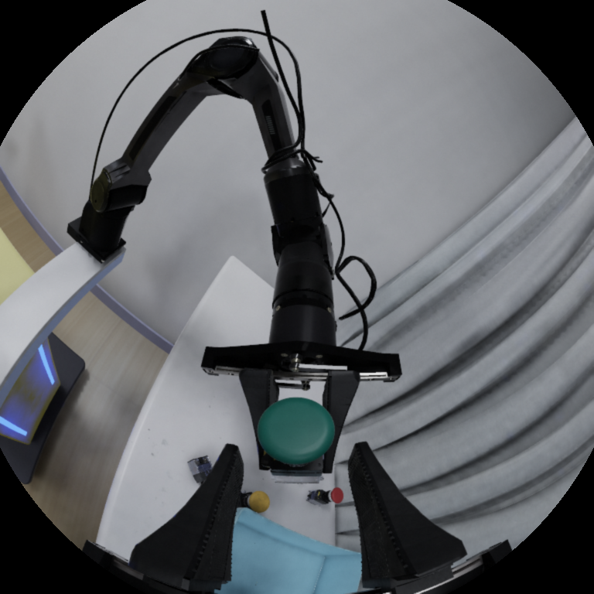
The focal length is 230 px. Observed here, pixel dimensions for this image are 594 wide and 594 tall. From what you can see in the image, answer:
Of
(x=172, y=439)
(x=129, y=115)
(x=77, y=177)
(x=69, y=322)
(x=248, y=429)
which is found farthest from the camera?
(x=69, y=322)

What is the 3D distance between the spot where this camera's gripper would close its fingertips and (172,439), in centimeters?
31.6

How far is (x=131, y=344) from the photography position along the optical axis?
3.087 feet

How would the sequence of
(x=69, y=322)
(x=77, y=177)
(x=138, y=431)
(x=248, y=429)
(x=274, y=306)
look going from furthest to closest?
(x=69, y=322), (x=77, y=177), (x=248, y=429), (x=138, y=431), (x=274, y=306)

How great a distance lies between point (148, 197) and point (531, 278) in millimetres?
1130

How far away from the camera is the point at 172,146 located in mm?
546

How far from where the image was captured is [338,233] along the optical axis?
0.706 m

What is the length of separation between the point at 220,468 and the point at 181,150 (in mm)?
793

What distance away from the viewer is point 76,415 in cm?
53.0

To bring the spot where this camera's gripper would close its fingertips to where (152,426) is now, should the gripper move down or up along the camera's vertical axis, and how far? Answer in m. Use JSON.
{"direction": "down", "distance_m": 0.127}

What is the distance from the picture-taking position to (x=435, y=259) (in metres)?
0.625

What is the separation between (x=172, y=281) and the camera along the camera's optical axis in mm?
837

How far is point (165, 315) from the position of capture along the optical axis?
0.944 meters

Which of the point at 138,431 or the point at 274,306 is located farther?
the point at 138,431

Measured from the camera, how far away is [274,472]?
109mm

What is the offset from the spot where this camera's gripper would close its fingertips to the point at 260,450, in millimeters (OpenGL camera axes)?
(-23, -22, -33)

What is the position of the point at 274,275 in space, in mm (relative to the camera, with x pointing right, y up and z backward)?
(-78, 75, -806)

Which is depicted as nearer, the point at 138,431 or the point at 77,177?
the point at 138,431

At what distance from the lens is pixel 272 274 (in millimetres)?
804

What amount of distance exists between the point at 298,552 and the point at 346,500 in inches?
6.93

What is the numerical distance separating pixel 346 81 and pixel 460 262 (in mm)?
610

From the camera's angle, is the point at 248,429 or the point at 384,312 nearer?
the point at 248,429

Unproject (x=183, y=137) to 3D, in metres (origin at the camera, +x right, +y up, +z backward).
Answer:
(-0.353, 0.497, -0.532)

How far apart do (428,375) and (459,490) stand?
27.5cm

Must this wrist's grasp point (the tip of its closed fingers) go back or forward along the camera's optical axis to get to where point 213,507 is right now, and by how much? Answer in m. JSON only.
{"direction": "back", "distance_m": 0.040}

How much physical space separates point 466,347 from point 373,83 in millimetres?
734

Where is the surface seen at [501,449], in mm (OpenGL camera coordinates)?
(383, -286, -236)
